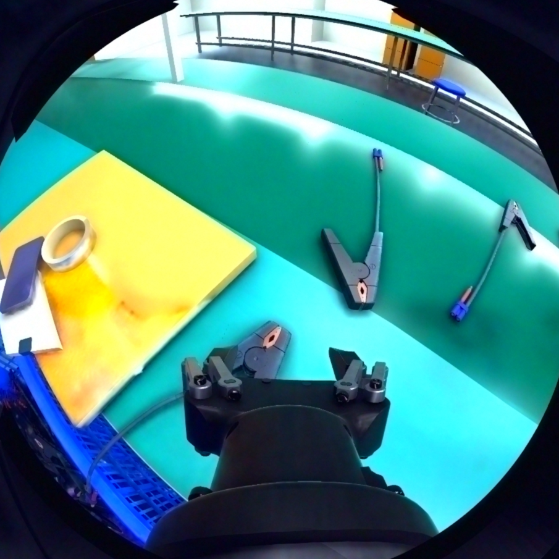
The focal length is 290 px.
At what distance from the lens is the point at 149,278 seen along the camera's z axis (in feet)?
1.085

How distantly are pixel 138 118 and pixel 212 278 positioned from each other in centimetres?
60.8

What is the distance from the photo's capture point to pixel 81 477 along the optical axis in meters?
0.394

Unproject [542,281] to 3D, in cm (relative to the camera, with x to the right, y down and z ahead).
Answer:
(47.9, 0.7, 36.7)

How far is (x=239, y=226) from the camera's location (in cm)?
40.8

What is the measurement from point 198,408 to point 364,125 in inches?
26.92

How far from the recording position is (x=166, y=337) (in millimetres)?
297

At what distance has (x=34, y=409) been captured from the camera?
1.449 ft

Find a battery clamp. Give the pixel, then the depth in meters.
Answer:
[516,211], 0.430 meters

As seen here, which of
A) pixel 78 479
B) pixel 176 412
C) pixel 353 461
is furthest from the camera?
pixel 78 479

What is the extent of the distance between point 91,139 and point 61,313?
1.811ft

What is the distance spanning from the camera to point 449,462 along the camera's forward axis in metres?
0.237

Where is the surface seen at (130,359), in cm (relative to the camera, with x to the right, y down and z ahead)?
(-16.2, 8.8, 27.5)

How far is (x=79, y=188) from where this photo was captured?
0.434 meters

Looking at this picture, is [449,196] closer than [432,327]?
No

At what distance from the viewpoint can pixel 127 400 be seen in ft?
0.893

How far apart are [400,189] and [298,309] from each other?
0.995 ft

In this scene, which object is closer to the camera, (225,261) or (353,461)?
(353,461)

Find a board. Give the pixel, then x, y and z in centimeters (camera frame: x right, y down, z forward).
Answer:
(159, 293), at (-14.3, 1.7, 32.0)
